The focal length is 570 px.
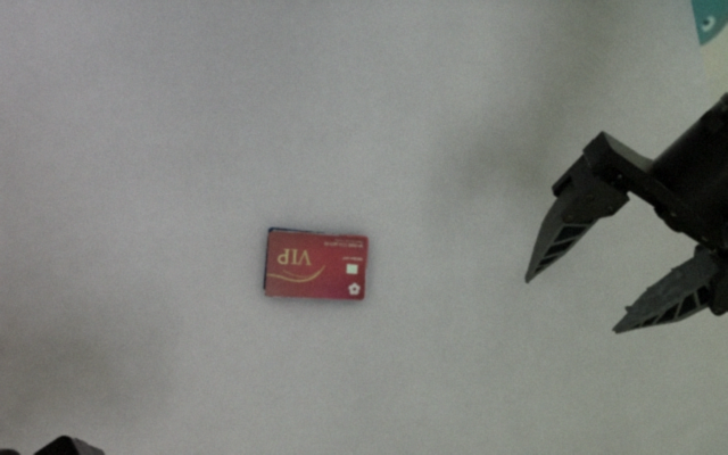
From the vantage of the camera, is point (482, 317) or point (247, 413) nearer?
point (247, 413)

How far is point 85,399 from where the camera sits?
0.44 metres

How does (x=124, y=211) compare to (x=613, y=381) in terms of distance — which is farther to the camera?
(x=613, y=381)

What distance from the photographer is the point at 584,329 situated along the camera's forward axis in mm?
574

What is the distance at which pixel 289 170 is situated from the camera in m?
0.50

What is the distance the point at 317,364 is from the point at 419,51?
308 millimetres

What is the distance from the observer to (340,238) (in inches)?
19.58

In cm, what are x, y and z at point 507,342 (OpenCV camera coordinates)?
(13.7, 11.0, 54.8)

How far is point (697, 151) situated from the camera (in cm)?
31.3

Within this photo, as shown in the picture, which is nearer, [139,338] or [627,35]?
[139,338]

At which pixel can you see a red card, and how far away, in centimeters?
(287, 261), 48.1 centimeters

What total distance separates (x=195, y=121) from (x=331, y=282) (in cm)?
17.9

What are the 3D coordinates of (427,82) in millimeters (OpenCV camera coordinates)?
(61, -140, 554)

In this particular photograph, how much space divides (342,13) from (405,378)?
340 mm

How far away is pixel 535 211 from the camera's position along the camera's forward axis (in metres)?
0.57

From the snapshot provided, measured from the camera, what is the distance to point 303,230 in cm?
50.1

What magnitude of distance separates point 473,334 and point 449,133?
193 millimetres

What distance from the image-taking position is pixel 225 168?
0.49m
